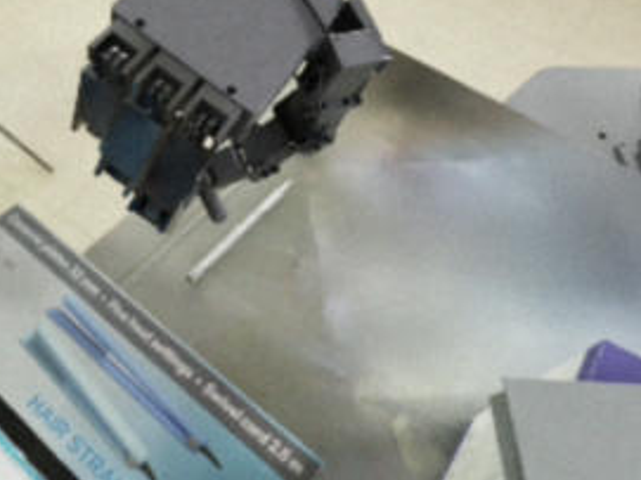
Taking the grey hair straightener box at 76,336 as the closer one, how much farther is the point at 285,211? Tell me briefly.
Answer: The point at 285,211 sits 15.8 centimeters further back.
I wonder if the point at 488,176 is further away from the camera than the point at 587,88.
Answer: no
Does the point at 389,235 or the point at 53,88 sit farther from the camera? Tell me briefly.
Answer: The point at 53,88 is more distant.
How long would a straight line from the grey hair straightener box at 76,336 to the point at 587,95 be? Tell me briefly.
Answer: Roughly 99.9 centimeters.
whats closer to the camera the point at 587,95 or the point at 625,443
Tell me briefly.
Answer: Should be the point at 625,443.
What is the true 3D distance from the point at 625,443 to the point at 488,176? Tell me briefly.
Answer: 34.8 centimeters
